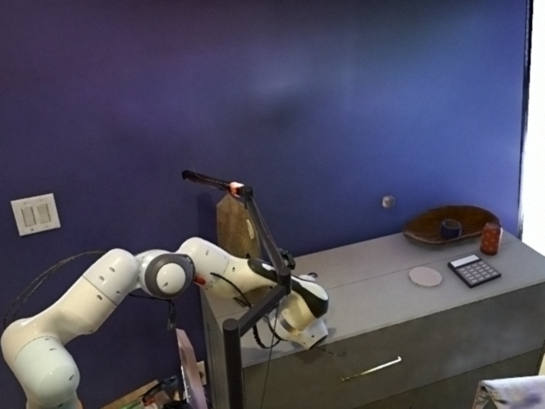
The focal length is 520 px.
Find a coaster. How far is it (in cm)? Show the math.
Position in the image: (419, 274)
Opposite edges: (409, 276), (441, 276)
Apparent size = 441 - 409 = 32 px
Actual size ≈ 11.7 cm
Depth = focal length * actual size / apparent size = 520 * 11.7 / 32 = 190.1 cm
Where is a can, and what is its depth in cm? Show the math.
Position in the image: (488, 234)
Opposite edges: (487, 255), (494, 222)
Apparent size = sqrt((494 - 487)^2 + (255 - 222)^2) = 34 px
Actual size ≈ 13.2 cm
Depth = focal length * actual size / apparent size = 520 * 13.2 / 34 = 201.9 cm
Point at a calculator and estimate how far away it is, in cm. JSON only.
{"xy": [474, 272], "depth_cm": 192.3}
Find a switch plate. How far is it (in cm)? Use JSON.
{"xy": [53, 223], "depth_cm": 170.2}
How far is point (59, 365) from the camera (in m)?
1.075
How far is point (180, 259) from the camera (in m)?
1.213
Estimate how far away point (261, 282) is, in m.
1.323
